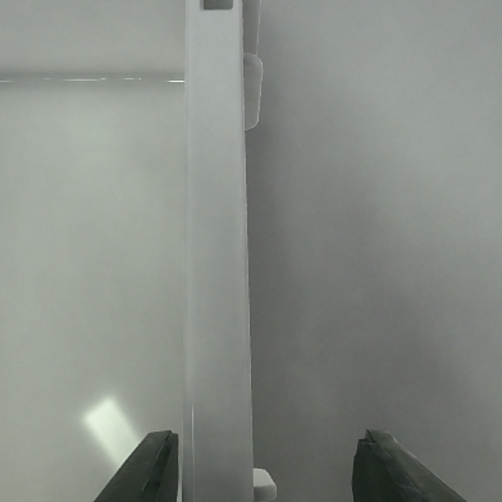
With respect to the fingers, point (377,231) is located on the right.
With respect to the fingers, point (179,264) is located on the left.
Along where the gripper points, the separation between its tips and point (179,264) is 6.1 cm.
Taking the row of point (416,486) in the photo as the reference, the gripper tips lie above it.
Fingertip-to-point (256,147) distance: 9.2 cm.
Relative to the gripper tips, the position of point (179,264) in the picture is higher.
